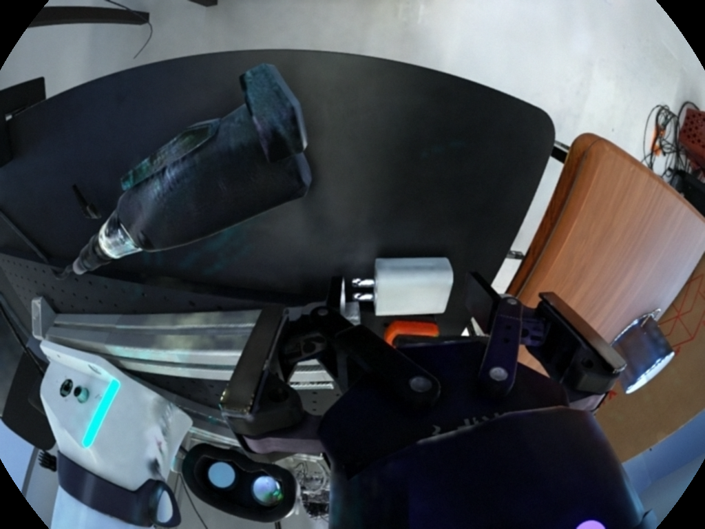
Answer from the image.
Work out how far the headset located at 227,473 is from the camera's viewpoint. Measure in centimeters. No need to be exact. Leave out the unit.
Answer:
33
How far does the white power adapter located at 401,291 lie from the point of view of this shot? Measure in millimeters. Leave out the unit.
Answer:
166
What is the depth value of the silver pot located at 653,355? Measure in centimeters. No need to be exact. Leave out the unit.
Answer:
18
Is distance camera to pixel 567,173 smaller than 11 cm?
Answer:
no
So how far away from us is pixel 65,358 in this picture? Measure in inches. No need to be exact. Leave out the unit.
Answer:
7
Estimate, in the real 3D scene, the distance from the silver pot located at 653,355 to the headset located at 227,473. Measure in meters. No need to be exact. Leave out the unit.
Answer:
0.63
